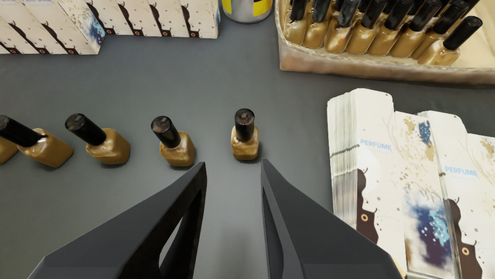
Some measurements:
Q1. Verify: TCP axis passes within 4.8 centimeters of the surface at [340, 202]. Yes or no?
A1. No

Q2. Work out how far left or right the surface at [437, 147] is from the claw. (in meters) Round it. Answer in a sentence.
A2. The off-center distance of the surface at [437, 147] from the gripper centerline is 0.18 meters right.

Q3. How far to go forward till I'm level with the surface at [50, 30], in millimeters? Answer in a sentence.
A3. The gripper's remaining advance to be level with the surface at [50, 30] is 191 millimeters.

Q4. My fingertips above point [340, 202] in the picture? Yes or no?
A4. Yes.

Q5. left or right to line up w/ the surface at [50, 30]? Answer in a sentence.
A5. For alignment with the surface at [50, 30], the direction of travel is left.

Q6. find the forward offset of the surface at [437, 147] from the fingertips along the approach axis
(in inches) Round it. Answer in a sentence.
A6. The approach-axis offset between the TCP and the surface at [437, 147] is 3 inches.

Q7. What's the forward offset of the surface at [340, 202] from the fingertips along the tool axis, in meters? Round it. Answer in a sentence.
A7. Ignoring sideways offset, the surface at [340, 202] is ahead of the fingertips along the approach axis by 0.04 meters.

